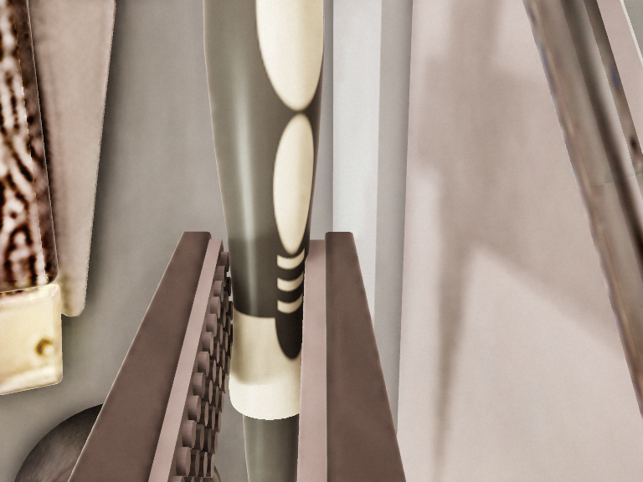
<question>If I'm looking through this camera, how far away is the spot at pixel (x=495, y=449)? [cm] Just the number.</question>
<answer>14.2</answer>
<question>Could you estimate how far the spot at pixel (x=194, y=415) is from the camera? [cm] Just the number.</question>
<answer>8.6</answer>
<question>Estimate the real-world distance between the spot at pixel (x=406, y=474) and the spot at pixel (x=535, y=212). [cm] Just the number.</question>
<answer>8.8</answer>
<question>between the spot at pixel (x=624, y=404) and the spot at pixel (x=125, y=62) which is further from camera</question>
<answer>spot at pixel (x=125, y=62)</answer>
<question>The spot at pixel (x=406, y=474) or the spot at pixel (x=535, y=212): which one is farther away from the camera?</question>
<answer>spot at pixel (x=406, y=474)</answer>
